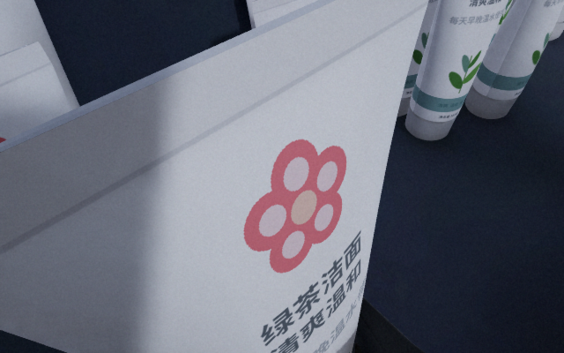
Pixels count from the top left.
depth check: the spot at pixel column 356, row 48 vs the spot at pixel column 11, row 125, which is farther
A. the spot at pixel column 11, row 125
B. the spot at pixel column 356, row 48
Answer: A
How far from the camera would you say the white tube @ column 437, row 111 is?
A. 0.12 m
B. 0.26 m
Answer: B
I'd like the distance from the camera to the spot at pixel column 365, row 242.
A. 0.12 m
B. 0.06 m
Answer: B
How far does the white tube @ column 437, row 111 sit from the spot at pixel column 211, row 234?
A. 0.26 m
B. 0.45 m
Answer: A
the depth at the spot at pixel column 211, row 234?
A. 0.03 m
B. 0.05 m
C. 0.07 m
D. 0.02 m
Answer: A
